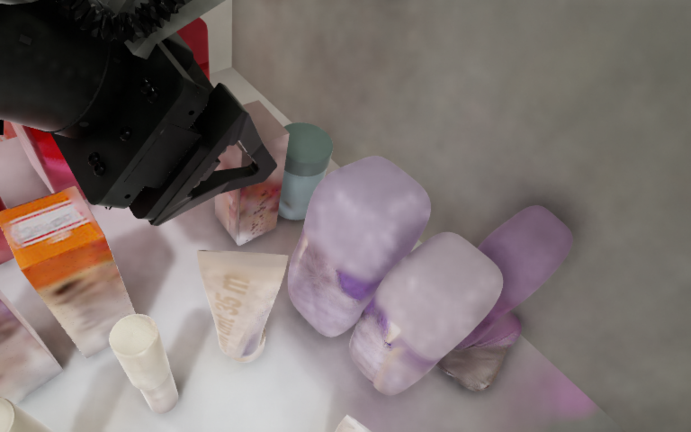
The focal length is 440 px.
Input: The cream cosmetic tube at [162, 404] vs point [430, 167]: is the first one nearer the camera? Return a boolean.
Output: True
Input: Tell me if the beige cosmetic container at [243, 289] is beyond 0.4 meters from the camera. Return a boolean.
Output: False
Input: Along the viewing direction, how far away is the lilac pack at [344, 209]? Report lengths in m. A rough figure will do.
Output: 0.21
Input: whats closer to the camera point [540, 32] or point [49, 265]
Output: point [49, 265]
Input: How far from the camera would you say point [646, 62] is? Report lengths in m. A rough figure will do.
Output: 0.20
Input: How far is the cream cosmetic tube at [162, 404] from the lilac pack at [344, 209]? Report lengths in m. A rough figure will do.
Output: 0.15
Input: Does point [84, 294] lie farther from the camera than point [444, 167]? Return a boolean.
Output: False
